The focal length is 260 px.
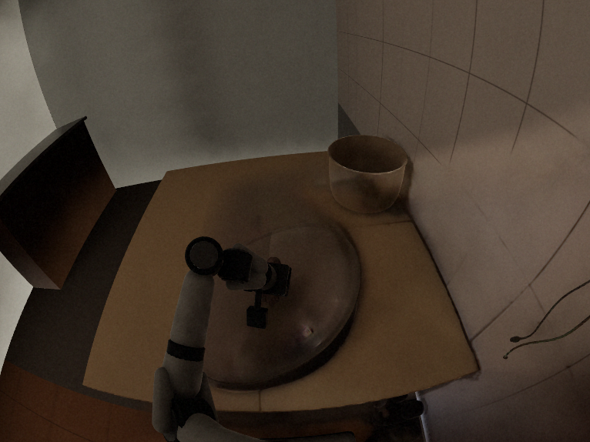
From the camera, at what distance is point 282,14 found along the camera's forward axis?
1.537 metres

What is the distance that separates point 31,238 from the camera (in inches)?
49.01

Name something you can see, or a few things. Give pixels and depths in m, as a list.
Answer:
- round open brown container [370,174]: 0.879 m
- round greyish-brown cookware [313,365]: 0.607 m
- black shoe [403,410]: 0.846 m

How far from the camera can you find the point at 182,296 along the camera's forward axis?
38.4cm

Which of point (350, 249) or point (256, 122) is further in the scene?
point (256, 122)

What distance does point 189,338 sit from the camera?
1.177 ft

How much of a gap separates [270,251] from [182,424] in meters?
0.565

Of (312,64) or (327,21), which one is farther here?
(312,64)

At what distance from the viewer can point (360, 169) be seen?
1202mm

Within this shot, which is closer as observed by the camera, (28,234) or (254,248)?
(254,248)

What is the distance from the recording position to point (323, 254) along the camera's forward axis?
0.786m

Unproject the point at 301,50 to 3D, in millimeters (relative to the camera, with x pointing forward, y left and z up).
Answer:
(1747, -50, 1313)

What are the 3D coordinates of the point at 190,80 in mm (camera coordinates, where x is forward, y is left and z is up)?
(1833, 850, 1145)

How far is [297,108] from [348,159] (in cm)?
115.7

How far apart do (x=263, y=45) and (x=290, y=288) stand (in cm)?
184.0

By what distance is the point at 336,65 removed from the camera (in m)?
1.842

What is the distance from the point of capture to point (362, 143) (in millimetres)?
1121

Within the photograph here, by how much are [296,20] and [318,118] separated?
0.869 m
